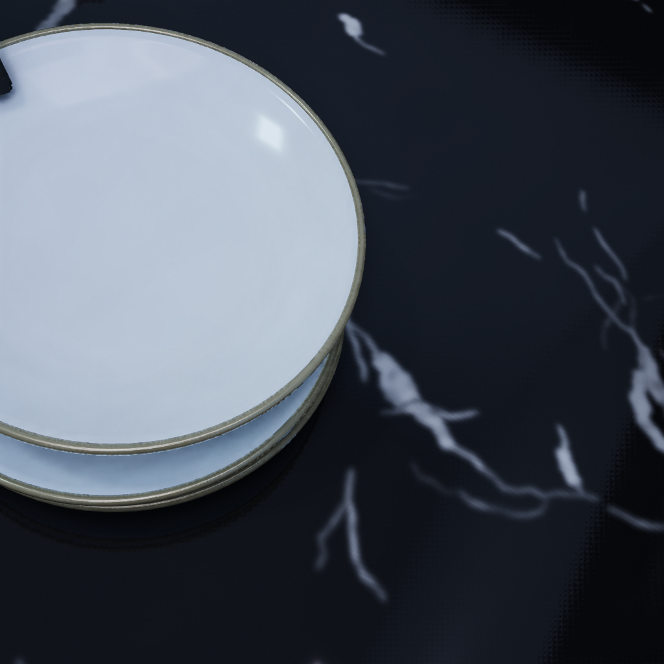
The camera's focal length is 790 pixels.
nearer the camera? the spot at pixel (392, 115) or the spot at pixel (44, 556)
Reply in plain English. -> The spot at pixel (44, 556), it seems.
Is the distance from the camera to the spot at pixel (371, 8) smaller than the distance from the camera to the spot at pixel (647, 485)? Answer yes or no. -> no
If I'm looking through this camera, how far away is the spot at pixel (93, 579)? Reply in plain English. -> Its depth is about 0.240 meters.
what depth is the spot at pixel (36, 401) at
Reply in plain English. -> It's 0.210 meters away.
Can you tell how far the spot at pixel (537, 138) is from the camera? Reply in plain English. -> 0.354 meters from the camera.
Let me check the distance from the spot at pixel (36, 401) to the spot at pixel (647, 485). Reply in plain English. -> It's about 0.208 meters.
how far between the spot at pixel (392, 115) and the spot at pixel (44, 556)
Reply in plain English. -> It's about 0.227 meters.
